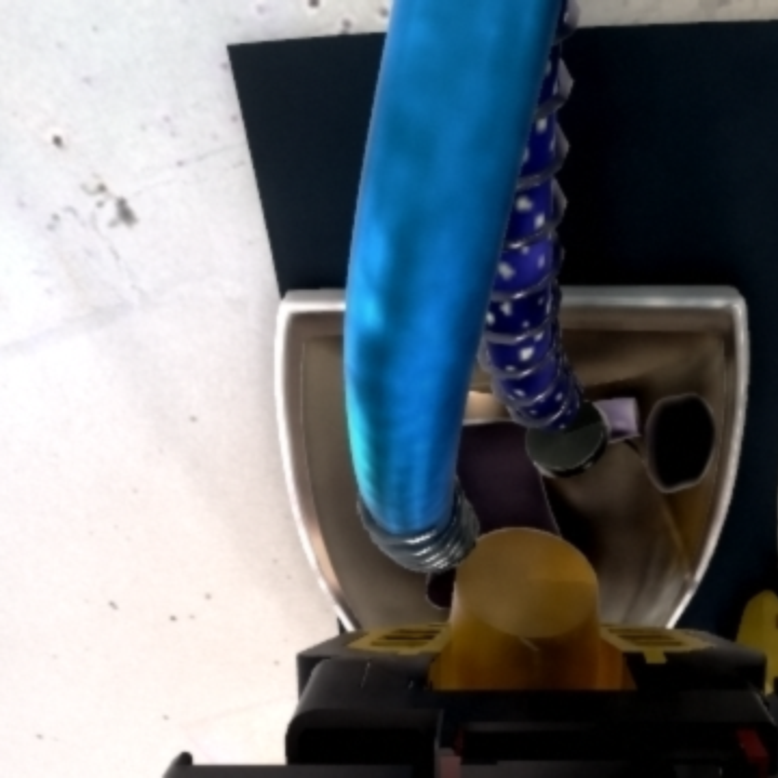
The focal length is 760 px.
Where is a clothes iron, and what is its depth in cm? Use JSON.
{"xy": [437, 413], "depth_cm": 7.0}
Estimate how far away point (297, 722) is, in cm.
11.0
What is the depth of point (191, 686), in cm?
31.3
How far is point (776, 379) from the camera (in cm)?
24.3
